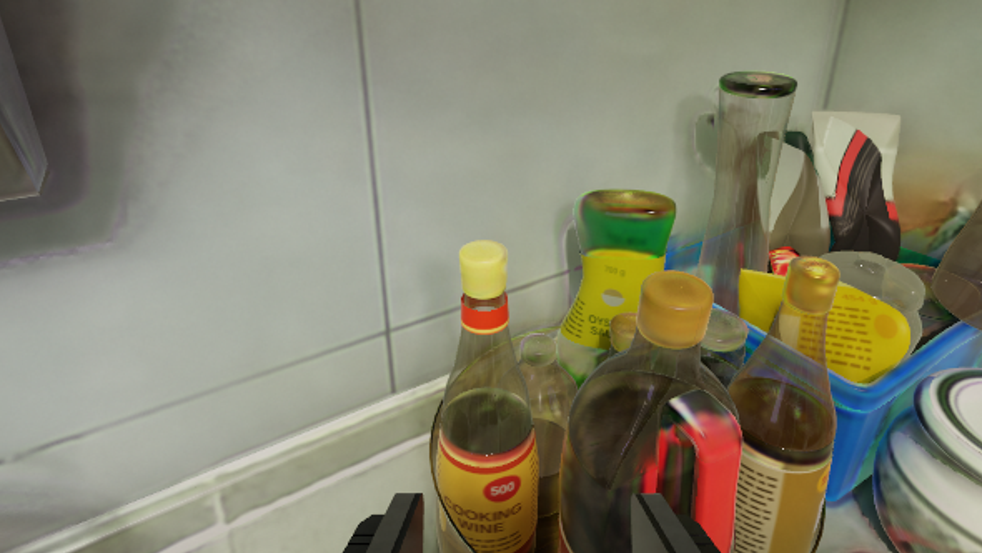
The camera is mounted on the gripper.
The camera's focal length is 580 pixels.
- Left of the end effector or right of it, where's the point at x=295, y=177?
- Left
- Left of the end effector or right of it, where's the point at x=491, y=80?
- Left
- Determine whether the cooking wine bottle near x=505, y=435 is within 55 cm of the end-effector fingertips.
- Yes
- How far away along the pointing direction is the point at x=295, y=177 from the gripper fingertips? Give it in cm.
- ~26.4 cm
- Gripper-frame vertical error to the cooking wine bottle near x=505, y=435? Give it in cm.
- Down 4.1 cm
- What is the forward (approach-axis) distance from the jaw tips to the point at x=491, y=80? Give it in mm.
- ~316 mm
